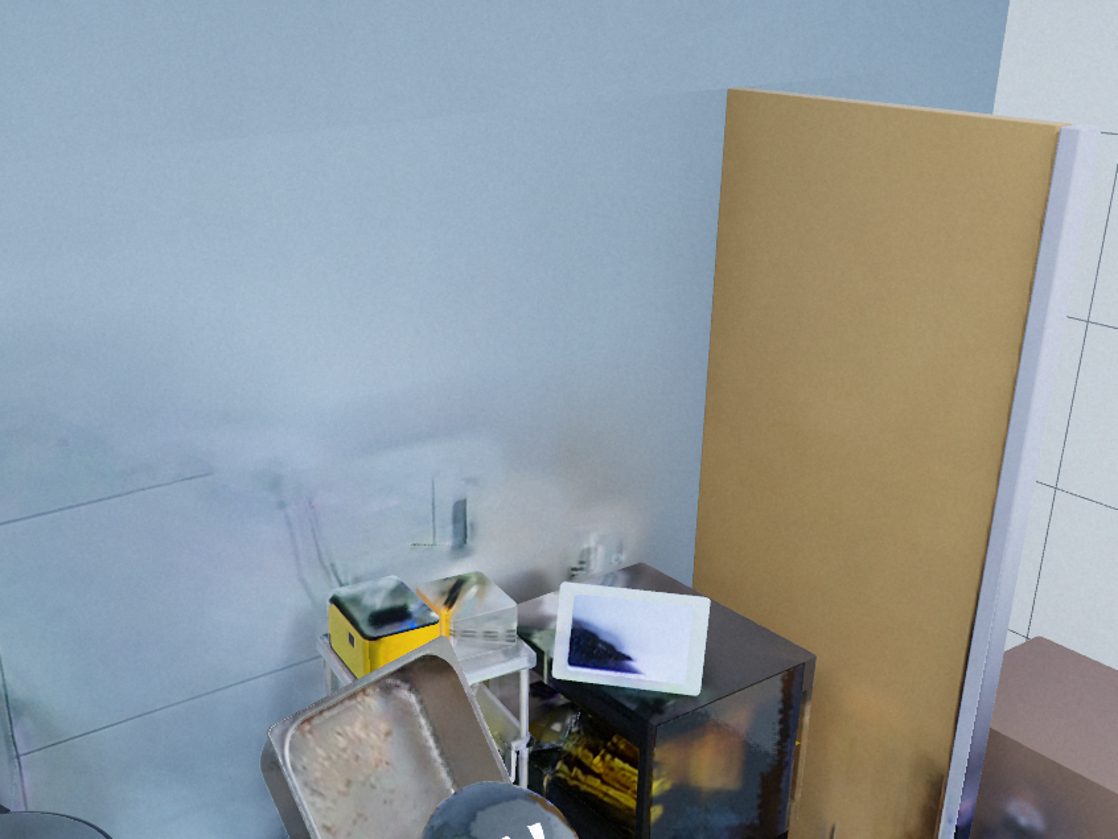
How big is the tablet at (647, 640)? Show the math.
Physical size ≈ 25.6 cm
Edge pixels: (556, 630), (705, 647)
Apparent size = sqrt((705 - 556)^2 + (647 - 630)^2) = 150 px
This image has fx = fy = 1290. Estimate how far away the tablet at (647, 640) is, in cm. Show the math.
Distance = focal length * physical size / apparent size = 1290 * 25.6 / 150 = 220.2 cm
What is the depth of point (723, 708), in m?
2.221
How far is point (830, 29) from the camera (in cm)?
256.0
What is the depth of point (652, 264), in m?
2.502
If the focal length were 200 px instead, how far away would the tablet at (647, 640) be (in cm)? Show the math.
Distance = focal length * physical size / apparent size = 200 * 25.6 / 150 = 34.1 cm
